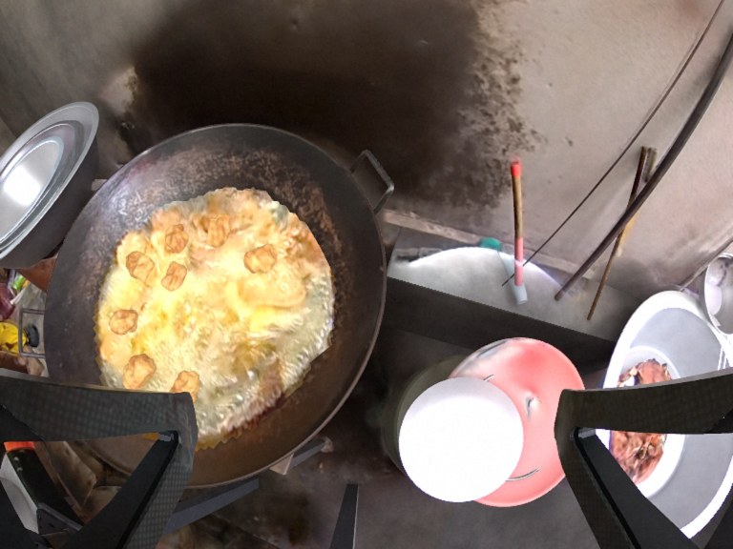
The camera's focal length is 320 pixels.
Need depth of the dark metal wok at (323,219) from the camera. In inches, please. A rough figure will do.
about 22 inches

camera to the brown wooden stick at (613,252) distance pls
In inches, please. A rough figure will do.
about 26 inches

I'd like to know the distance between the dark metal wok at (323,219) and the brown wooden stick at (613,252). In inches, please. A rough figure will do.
about 28 inches

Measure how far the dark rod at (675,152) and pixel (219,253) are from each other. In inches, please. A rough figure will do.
about 36 inches

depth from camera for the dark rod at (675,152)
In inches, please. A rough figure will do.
about 15 inches

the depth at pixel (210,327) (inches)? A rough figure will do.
about 20 inches

